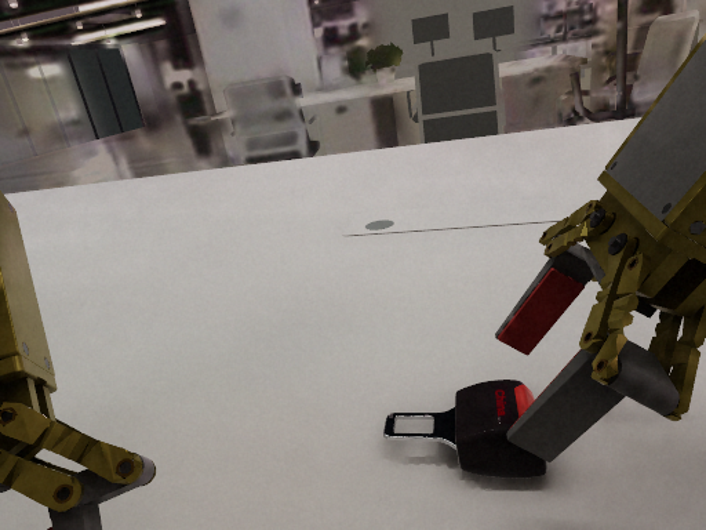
The short buckle extender @ <479, 413> is how far from the camera? Roughly is fine.
=> Its depth is about 27 centimetres.
How far into the scene is the spot at pixel <668, 178>, counting from the camera? Roughly is fine.
=> I'd estimate 20 centimetres.
Measure the short buckle extender @ <479, 413> to the spot at pixel <196, 518>, straight line. Roughly is fine.
=> That's roughly 17 centimetres.
Is the spot at pixel <644, 236> at less than 14 centimetres from the camera?
=> no
